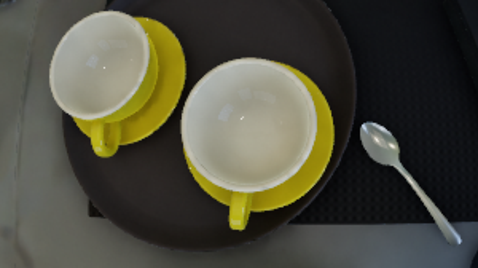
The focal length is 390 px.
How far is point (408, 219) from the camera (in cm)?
30.7
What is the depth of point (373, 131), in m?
0.32
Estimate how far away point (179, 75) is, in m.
0.34
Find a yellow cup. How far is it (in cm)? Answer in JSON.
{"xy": [266, 142], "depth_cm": 31.6}
